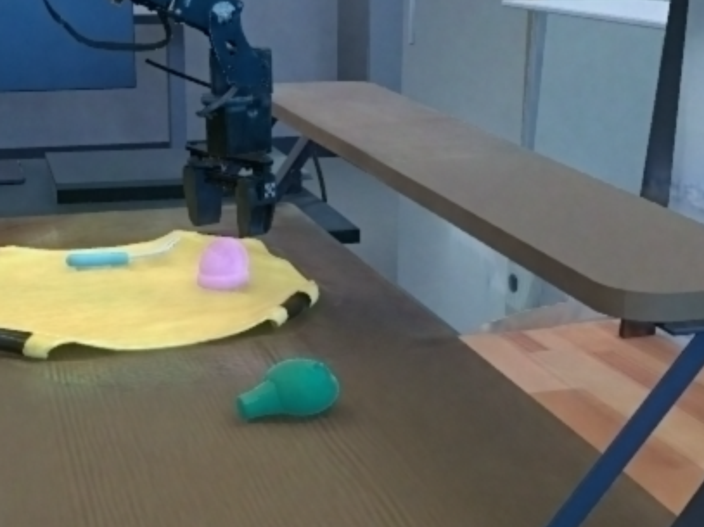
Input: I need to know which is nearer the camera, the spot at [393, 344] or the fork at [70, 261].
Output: the spot at [393, 344]
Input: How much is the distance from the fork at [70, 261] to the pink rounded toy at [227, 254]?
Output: 6.0 inches
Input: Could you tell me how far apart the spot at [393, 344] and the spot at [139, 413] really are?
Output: 8.3 inches
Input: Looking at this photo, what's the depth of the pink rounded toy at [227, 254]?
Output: 39.9 inches
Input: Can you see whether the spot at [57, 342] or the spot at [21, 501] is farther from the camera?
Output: the spot at [57, 342]
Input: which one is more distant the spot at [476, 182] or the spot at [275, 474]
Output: the spot at [476, 182]
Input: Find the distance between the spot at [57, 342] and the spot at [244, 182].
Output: 7.6 inches
